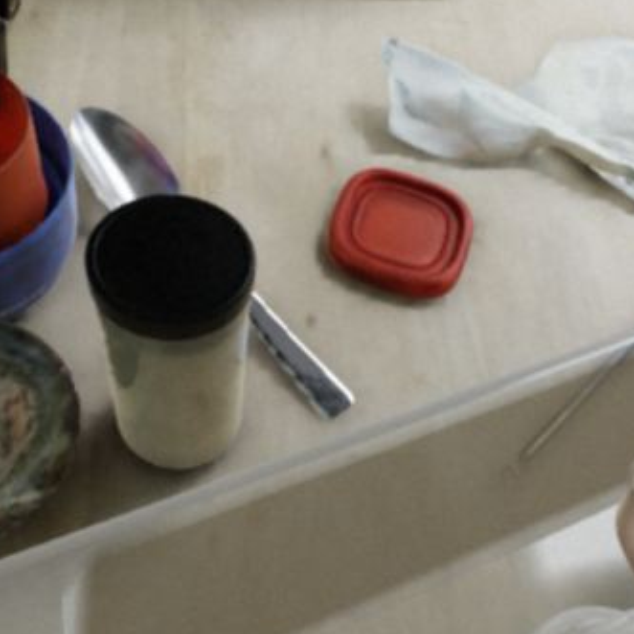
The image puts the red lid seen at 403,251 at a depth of 38.6 centimeters.
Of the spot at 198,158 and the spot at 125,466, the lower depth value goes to the spot at 125,466.
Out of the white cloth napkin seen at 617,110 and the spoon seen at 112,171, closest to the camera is the spoon.
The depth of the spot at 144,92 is 43.5 centimeters.
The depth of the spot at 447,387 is 35.5 centimeters.
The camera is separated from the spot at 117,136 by 39.2 centimeters.
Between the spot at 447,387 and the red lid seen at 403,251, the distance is 7.1 centimeters.
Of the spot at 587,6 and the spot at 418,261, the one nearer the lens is the spot at 418,261.
